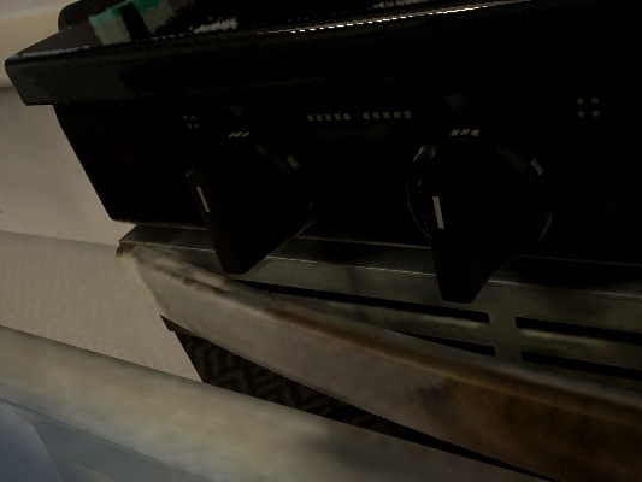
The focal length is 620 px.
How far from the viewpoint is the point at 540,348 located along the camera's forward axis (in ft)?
0.84

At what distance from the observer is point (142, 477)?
0.10 meters

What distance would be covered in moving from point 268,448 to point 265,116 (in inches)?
7.57

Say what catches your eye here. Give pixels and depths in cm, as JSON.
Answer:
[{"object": "stove knob", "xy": [265, 181], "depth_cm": 25.0}]

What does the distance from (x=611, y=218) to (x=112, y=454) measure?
0.17 m

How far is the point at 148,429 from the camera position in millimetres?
90

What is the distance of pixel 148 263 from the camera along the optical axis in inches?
13.27

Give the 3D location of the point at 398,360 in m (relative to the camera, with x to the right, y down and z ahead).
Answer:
(0.029, 0.044, 0.230)

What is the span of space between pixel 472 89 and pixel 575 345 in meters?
0.11

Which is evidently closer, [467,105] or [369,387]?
[467,105]

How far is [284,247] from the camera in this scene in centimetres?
30.9

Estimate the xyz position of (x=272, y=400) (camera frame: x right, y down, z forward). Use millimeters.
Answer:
(-31, 102, 400)

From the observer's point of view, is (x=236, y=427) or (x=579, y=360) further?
(x=579, y=360)

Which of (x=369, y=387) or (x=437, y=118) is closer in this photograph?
(x=437, y=118)

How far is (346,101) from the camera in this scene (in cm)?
23.3

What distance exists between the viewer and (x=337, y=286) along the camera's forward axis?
0.29m

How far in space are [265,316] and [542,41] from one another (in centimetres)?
16.0

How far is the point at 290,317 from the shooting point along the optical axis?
0.872 ft
